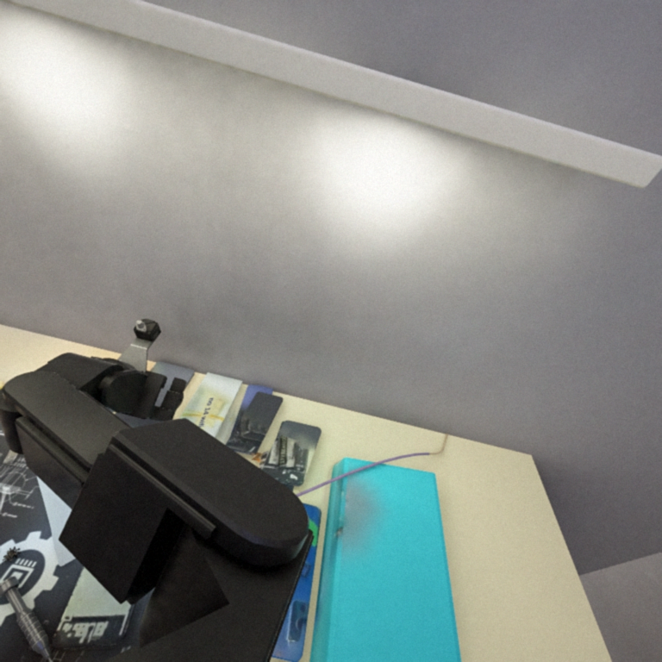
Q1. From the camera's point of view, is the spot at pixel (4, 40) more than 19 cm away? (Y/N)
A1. Y

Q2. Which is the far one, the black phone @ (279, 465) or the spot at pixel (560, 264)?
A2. black phone @ (279, 465)

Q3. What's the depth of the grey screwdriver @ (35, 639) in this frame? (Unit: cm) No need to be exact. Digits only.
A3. 32

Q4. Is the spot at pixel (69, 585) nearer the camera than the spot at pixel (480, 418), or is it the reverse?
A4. spot at pixel (69, 585)

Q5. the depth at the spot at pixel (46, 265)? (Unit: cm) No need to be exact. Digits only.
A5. 50

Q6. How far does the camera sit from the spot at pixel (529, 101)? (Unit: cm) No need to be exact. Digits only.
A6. 29

